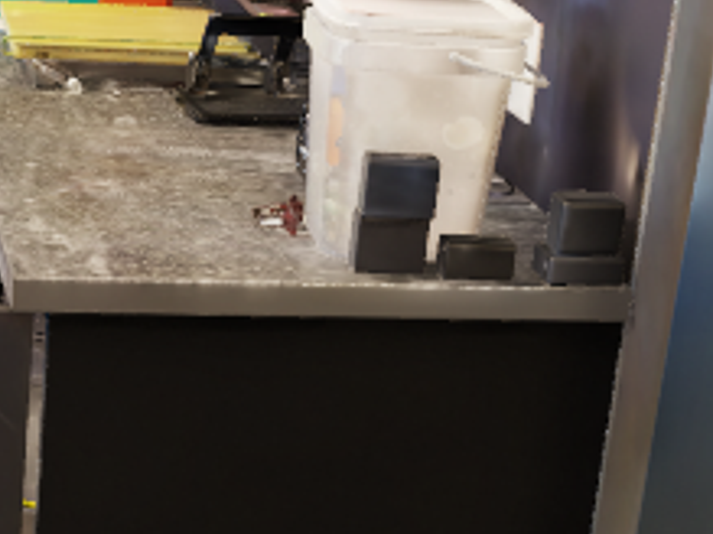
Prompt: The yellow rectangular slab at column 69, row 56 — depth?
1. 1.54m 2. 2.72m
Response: 2

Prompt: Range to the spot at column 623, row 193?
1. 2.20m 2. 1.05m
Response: 1

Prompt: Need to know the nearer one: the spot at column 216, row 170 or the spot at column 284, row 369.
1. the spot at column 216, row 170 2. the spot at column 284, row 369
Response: 2

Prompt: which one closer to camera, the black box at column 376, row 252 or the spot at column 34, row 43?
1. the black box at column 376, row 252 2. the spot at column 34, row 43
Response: 1

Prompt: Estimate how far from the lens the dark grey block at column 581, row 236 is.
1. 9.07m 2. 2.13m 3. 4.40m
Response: 2

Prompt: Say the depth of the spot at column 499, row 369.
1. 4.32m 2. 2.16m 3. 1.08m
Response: 2

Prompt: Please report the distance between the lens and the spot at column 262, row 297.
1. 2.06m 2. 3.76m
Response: 1

